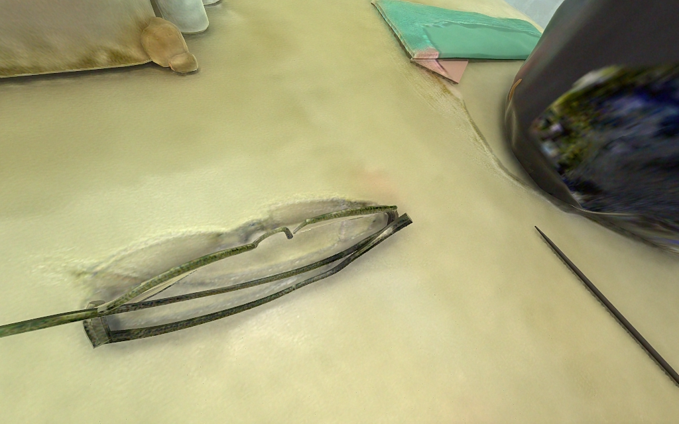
**So which is further, the thin dark rod at pixel [587, 283] or the pink paper at pixel [451, 69]?**
That would be the pink paper.

**Need the closer of the eyeglasses at pixel [89, 320] and the green cloth at pixel [437, 34] to the camera.**
Looks like the eyeglasses.

**Estimate depth: the point at [526, 161]. Measure in centimeters.**
Around 15.1 cm.

